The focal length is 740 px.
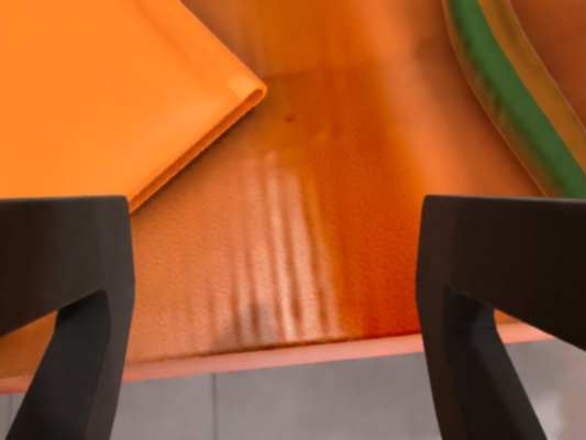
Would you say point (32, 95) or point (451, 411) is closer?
point (451, 411)

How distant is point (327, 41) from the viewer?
177mm

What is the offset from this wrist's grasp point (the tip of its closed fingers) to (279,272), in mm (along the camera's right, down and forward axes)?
(-1, 8, 65)

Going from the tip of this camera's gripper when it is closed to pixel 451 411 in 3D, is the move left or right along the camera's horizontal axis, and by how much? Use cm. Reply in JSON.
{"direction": "right", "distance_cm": 1.9}

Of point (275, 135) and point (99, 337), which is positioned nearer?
point (99, 337)

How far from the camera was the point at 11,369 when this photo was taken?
6.47 inches

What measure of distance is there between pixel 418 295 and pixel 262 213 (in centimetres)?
7.5

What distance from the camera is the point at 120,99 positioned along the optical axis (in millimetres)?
162

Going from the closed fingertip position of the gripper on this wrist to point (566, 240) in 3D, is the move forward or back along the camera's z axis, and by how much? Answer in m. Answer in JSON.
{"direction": "back", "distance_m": 0.044}

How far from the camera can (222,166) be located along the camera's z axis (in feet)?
0.561

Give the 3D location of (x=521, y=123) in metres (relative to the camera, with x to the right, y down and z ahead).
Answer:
(0.044, -0.019, 0.144)

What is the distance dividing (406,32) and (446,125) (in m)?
0.026

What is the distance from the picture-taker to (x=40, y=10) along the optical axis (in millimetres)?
174

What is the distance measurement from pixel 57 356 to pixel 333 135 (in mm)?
102

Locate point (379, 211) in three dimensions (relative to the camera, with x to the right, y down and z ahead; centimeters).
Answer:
(1.9, -0.2, 16.0)

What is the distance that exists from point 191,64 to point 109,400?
10.1 cm

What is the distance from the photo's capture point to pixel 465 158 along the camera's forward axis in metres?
0.161

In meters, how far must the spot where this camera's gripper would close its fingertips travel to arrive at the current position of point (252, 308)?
0.066

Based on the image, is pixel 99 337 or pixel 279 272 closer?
pixel 99 337

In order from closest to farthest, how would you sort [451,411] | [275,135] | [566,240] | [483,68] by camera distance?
[566,240] → [451,411] → [483,68] → [275,135]

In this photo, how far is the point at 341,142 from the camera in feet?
0.549

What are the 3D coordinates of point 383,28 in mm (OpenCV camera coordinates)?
(21, -45, 175)

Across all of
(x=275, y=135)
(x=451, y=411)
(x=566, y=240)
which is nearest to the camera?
(x=566, y=240)

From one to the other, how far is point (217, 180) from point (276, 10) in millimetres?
47

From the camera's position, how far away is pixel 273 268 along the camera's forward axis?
16.1 centimetres

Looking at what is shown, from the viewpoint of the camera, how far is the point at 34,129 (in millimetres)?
164

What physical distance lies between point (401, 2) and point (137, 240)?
0.275 ft
